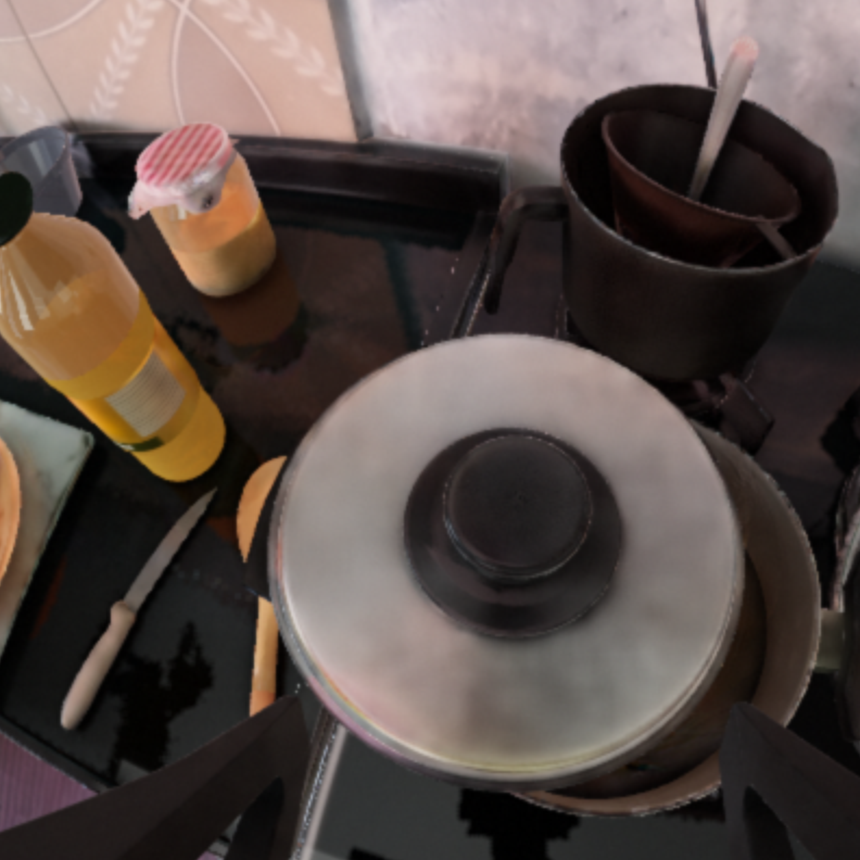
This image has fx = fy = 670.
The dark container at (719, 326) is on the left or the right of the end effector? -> right
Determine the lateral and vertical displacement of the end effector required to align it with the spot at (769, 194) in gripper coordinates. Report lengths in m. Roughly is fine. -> 0.14 to the right, 0.10 up
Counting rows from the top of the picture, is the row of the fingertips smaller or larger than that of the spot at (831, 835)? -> smaller
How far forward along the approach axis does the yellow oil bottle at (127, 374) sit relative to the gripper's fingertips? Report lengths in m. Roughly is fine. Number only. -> 0.24
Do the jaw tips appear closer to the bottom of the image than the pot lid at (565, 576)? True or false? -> true
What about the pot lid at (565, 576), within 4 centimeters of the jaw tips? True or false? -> false
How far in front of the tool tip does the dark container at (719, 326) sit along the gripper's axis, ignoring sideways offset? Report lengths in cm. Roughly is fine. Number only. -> 25
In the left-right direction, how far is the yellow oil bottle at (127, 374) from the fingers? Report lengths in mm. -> 224 to the left
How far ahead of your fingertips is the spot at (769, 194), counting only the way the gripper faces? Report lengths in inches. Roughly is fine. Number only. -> 12
